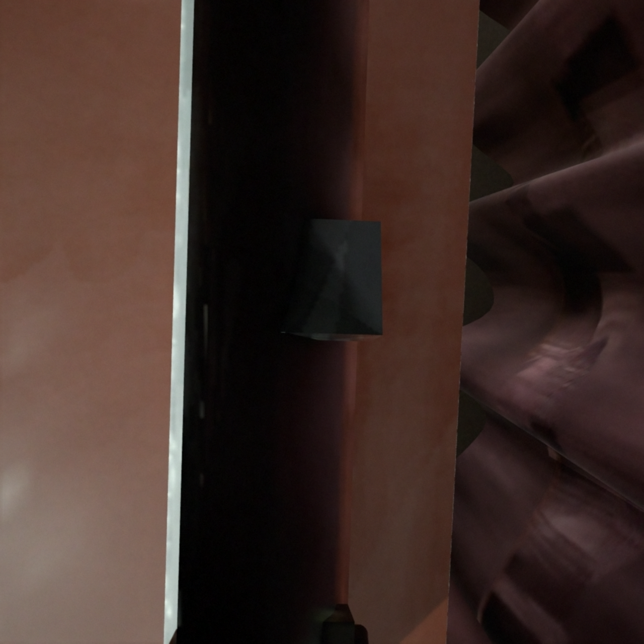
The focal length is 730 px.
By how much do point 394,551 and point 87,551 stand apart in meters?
0.187

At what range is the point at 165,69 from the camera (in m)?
0.434

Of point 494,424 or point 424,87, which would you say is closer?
point 424,87

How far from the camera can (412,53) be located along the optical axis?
43.9 cm

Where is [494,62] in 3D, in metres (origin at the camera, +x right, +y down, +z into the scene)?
(0.133, -0.200, 0.566)

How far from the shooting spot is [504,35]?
0.910 meters

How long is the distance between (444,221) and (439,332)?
0.220 feet

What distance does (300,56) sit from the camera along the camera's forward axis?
10.1 centimetres

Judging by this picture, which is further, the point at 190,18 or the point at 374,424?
the point at 374,424

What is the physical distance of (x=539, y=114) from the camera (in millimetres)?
575

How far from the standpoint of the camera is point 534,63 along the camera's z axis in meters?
0.511

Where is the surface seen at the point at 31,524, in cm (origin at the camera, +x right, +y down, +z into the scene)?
(-17.6, 12.3, 44.5)

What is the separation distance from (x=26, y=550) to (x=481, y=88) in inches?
19.38

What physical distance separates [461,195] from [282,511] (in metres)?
0.369

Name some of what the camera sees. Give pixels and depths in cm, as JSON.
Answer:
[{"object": "black monitor", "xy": [254, 367], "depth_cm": 9.7}]

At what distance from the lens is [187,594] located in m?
0.092

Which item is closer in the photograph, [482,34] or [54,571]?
[54,571]

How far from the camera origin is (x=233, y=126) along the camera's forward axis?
9.2 cm
